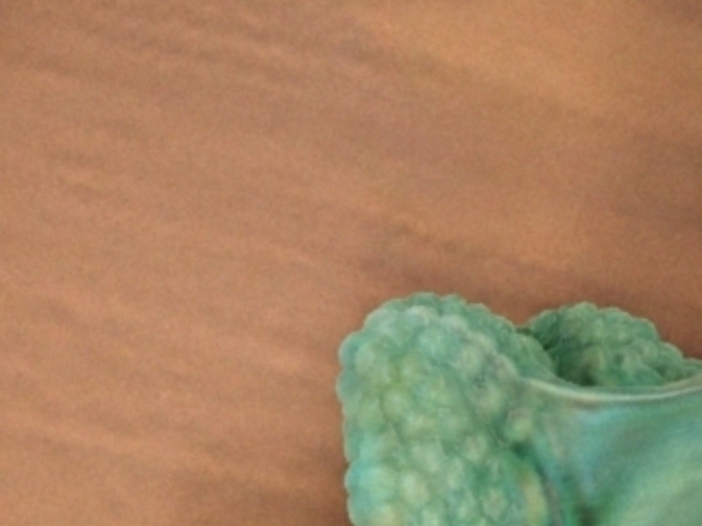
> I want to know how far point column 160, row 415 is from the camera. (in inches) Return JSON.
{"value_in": 19.1}
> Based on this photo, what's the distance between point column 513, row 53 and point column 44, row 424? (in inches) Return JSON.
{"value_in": 2.6}
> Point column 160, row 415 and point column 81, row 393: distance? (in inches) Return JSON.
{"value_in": 0.3}
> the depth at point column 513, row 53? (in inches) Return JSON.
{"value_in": 20.1}
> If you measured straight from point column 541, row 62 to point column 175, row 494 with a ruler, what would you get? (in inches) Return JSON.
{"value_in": 2.4}
